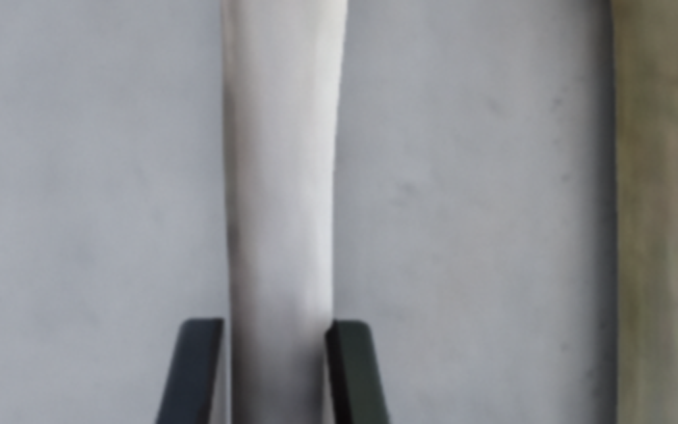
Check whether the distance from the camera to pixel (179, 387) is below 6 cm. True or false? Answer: False.
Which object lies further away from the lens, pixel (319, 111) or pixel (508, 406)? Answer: Pixel (508, 406).
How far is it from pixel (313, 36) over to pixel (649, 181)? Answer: ~8.0 cm.
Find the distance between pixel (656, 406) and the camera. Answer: ~15.1 cm.
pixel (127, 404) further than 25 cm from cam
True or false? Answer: False.
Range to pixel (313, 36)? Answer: ~10.3 cm.
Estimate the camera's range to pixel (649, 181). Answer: ~14.8 cm.
